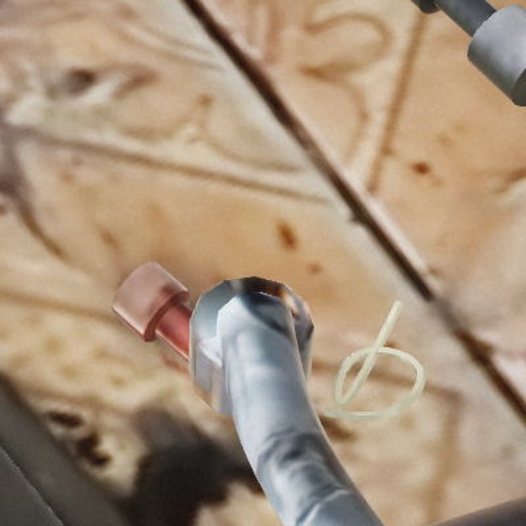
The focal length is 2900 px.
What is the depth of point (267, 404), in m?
0.481
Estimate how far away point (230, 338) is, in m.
0.499
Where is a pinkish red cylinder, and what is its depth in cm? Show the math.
Position in the image: (149, 300)
Endpoints: (141, 339), (186, 288)
Size in the image = √((186 − 141)² + (339 − 288)²) = 68 px
True size ≈ 1.4 cm
Distance = focal length × true size ÷ size in the image = 2900 × 1.4 ÷ 68 = 59.7 cm
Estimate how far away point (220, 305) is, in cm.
51.3
